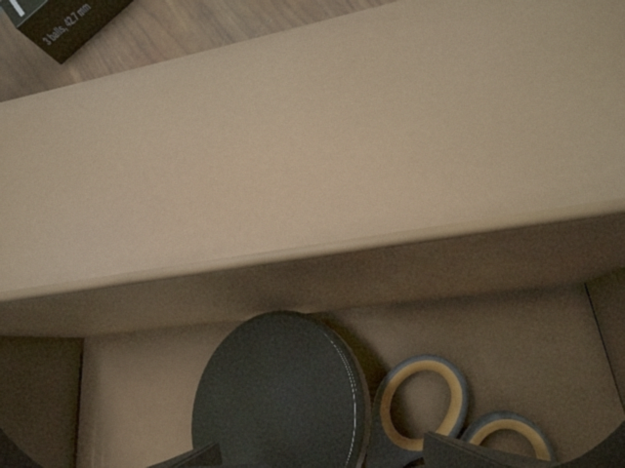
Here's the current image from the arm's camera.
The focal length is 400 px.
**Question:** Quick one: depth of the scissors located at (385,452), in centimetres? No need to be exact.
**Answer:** 19

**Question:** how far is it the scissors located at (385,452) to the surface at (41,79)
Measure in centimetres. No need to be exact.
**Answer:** 41

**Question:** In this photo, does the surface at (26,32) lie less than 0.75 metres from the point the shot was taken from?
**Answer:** Yep

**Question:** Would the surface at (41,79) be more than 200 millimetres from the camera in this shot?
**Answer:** Yep

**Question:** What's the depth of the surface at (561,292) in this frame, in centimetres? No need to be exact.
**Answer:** 20

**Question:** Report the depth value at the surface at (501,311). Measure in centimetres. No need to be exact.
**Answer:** 21

